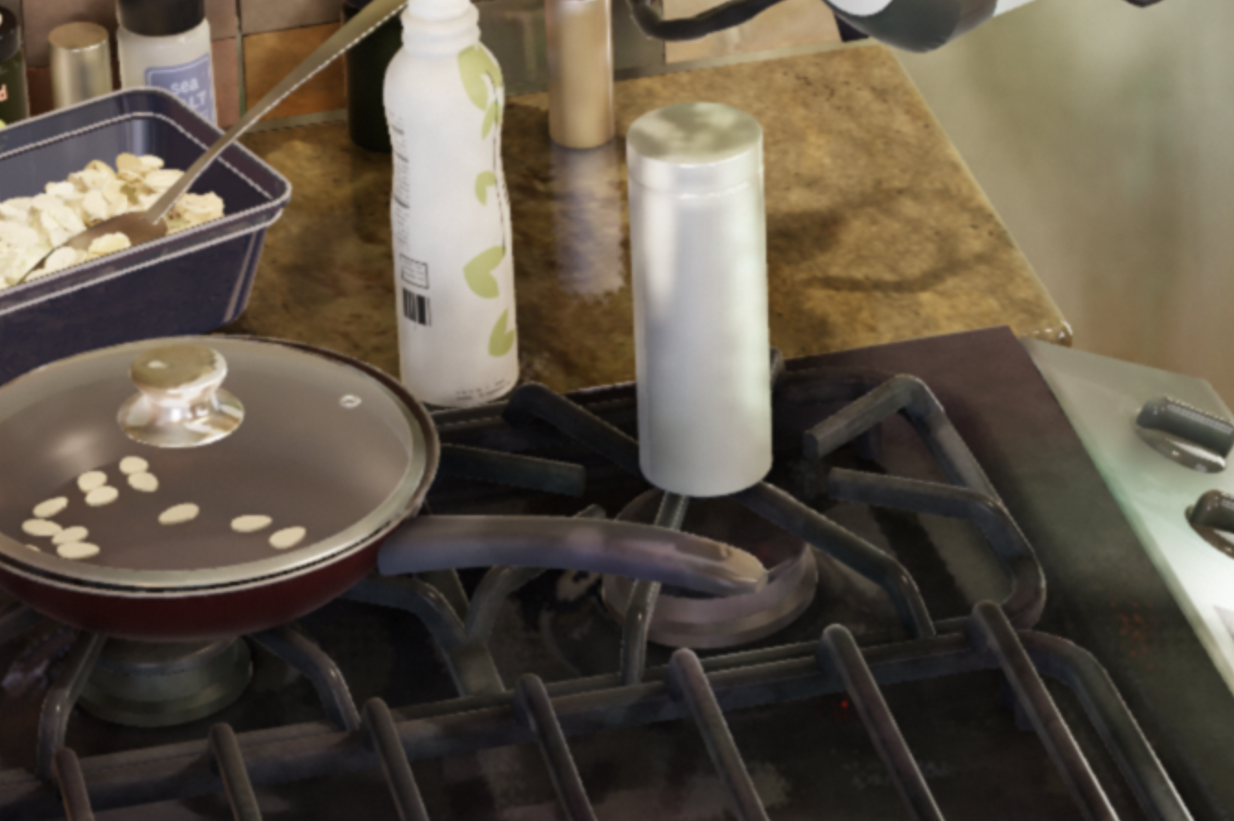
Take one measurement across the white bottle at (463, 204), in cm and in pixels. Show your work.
Actual size ≈ 5.1 cm
Opposite edges: (390, 209), (508, 202)
Size in the image = √((508 - 390)² + (209 - 202)²) = 118 px
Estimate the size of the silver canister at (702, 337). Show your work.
Actual size ≈ 16.1 cm
Opposite edges: (692, 103), (709, 496)
Size in the image = √((709 - 692)² + (496 - 103)²) = 393 px
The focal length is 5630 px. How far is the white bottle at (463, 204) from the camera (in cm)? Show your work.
Distance = focal length × actual size / size in the image = 5630 × 5.1 / 118 = 243.3 cm
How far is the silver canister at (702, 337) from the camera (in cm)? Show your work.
Distance = focal length × actual size / size in the image = 5630 × 16.1 / 393 = 230.6 cm
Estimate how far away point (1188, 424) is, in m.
2.42
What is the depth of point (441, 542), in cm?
217.4
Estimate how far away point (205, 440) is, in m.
2.21
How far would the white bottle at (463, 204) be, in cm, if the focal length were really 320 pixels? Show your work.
Distance = focal length × actual size / size in the image = 320 × 5.1 / 118 = 13.8 cm
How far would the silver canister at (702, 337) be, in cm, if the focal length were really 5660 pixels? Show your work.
Distance = focal length × actual size / size in the image = 5660 × 16.1 / 393 = 231.9 cm
